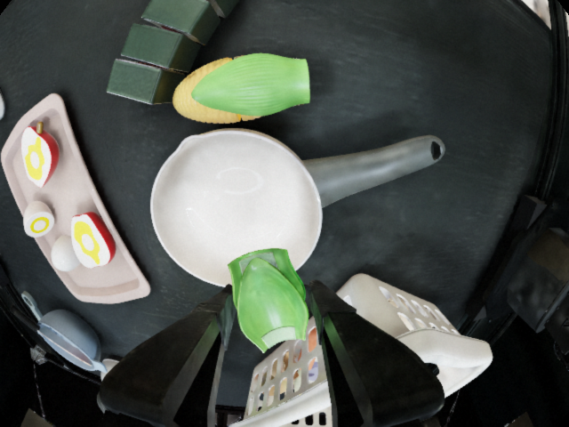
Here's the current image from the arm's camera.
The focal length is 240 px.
**i need the depth for the spot at (208, 17)
a) 46 mm b) 22 mm c) 202 mm d) 97 mm**
d

**i need the depth for the toy apple at (100, 245)
a) 293 mm b) 161 mm**
b

**i need the depth for the pan at (243, 185)
a) 170 mm b) 282 mm**
a

**i need the depth for the husk leaf at (234, 266)
a) 46 mm b) 100 mm**
b

